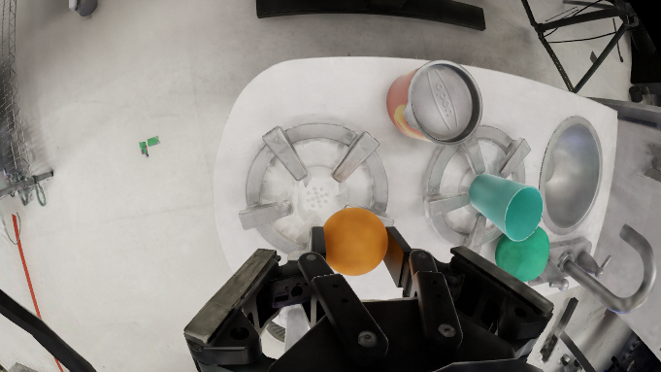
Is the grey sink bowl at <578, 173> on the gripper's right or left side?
right
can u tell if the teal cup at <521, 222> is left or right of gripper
right
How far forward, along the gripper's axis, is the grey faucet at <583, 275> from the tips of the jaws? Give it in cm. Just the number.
3.2
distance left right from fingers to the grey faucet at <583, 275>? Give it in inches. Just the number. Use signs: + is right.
+13.4
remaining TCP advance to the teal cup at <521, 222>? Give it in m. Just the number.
0.029
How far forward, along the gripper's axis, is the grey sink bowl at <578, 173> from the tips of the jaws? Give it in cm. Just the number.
12.9
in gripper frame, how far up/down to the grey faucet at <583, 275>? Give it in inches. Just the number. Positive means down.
+2.7
